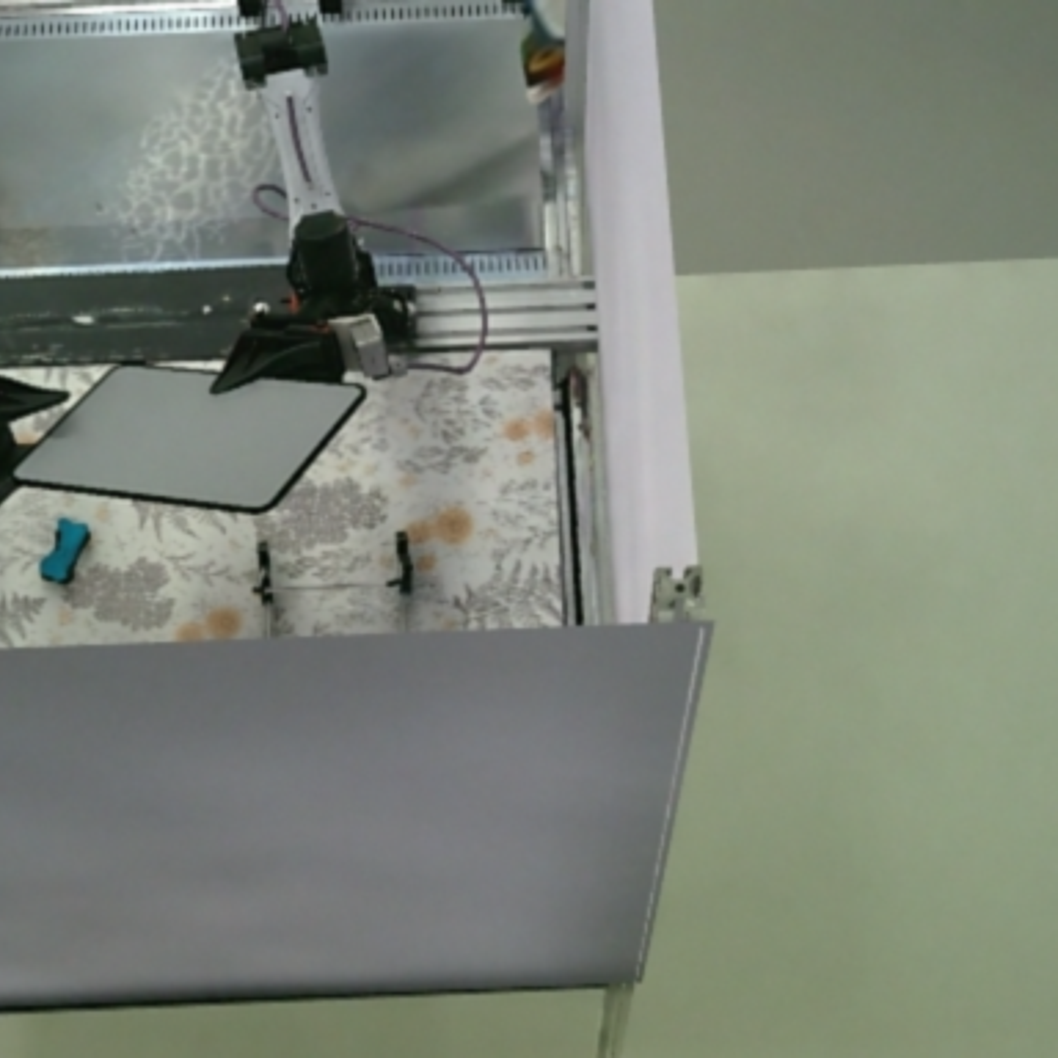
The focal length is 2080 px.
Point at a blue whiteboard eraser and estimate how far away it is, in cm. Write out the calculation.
Position in the image: (61, 555)
Edges: (52, 581), (77, 523)
Apparent size = sqrt((77 - 52)^2 + (581 - 523)^2) = 63 px
True size ≈ 7.2 cm
Depth = focal length * true size / apparent size = 2080 * 7.2 / 63 = 237.7 cm
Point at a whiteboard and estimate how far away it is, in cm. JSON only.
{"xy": [169, 450], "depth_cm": 197.9}
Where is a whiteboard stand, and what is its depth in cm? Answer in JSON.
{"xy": [400, 582], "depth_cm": 231.4}
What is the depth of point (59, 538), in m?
2.355
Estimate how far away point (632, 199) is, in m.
1.796
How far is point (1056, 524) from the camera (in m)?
3.183
